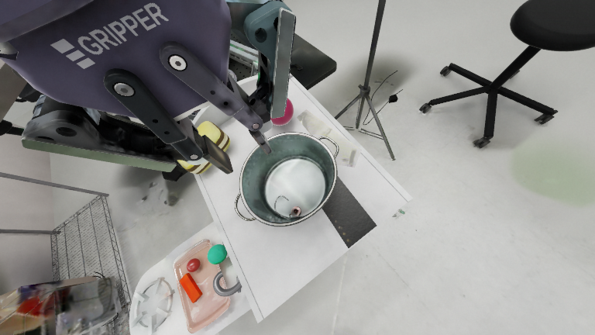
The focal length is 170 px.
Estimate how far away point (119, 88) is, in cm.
7.1
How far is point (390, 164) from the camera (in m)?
1.088
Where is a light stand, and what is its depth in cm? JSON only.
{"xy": [366, 87], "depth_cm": 88.7}
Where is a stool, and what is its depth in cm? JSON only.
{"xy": [567, 17], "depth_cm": 66.2}
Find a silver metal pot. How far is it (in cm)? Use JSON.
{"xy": [277, 171], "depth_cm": 27.2}
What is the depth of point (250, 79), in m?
0.307
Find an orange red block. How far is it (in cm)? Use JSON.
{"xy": [190, 290], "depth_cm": 54.1}
